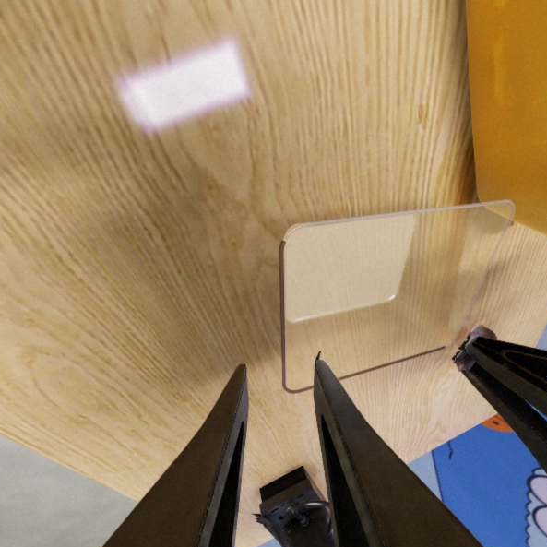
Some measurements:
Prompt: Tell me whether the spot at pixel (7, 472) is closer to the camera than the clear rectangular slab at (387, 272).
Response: No

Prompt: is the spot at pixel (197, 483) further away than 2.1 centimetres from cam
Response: Yes

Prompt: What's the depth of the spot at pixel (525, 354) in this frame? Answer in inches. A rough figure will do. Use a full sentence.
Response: Along the camera's viewing axis, the spot at pixel (525, 354) is 4 inches out.

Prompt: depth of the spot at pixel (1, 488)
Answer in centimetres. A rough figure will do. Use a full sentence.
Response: Looking through the camera, the spot at pixel (1, 488) is about 116 centimetres away.

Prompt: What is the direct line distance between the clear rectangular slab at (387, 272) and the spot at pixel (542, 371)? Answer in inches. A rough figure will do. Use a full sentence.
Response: A string stretched from the clear rectangular slab at (387, 272) to the spot at pixel (542, 371) would measure 4 inches.

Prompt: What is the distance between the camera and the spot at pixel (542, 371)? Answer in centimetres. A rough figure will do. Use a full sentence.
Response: The estimated depth of the spot at pixel (542, 371) from the camera is 10 centimetres.

